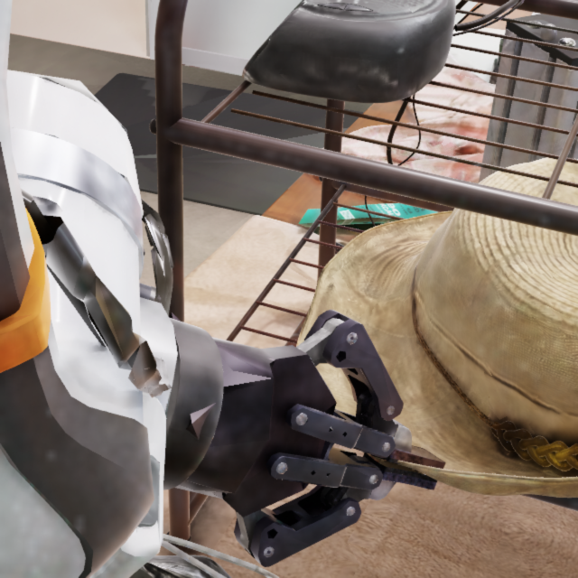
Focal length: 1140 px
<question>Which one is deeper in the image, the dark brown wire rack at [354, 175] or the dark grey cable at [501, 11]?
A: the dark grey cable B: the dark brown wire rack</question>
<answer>A</answer>
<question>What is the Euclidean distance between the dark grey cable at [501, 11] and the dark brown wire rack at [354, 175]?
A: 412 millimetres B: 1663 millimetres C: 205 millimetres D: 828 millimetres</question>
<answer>C</answer>
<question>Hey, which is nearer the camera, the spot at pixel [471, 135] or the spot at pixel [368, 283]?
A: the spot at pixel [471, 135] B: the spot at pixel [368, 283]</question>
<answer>B</answer>
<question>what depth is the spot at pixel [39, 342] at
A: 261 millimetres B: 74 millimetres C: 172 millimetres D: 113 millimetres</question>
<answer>A</answer>
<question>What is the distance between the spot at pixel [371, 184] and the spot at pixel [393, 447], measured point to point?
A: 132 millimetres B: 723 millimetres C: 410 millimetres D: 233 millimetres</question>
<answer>A</answer>
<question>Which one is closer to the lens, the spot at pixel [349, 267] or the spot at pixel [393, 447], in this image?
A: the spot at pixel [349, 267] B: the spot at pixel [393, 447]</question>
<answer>B</answer>
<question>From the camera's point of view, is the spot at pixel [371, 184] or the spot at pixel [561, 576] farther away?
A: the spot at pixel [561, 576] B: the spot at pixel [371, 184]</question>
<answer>A</answer>
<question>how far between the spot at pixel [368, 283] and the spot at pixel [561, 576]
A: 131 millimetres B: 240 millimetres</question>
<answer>B</answer>
